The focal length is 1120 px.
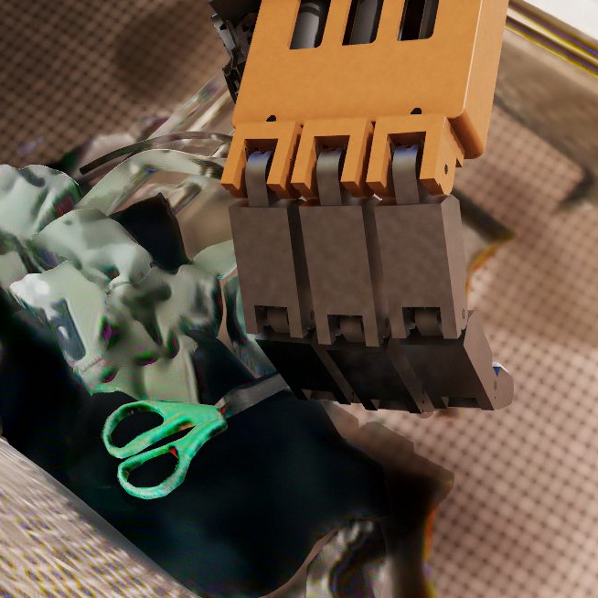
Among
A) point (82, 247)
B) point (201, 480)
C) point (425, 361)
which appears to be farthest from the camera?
point (82, 247)

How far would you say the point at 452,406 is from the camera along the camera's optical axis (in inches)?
22.30

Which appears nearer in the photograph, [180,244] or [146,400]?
[146,400]

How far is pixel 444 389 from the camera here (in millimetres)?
545

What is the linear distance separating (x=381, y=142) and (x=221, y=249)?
8.02 inches

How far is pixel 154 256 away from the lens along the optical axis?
672 millimetres

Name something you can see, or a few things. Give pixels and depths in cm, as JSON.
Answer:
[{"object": "green handled scissors", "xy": [243, 395], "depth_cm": 62.7}, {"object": "crumpled green fabric scrap", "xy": [163, 343], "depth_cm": 64.0}, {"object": "pale green fabric scrap", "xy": [81, 313], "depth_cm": 64.0}, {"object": "long looped fabric scrap", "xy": [103, 198], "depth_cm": 68.3}]

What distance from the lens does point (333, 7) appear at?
539 mm

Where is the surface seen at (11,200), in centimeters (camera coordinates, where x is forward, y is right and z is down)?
(67.2, -17.2, -5.9)

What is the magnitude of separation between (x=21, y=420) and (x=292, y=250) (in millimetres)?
212

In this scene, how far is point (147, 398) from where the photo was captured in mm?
632

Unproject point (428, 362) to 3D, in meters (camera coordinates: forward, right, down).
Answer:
(0.526, 0.061, 0.030)

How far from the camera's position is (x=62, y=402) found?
634 mm

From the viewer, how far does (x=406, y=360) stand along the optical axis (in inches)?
21.61

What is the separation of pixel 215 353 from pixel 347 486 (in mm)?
109

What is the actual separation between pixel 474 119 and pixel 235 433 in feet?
0.76

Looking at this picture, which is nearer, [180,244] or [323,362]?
[323,362]

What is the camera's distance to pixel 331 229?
1.656ft
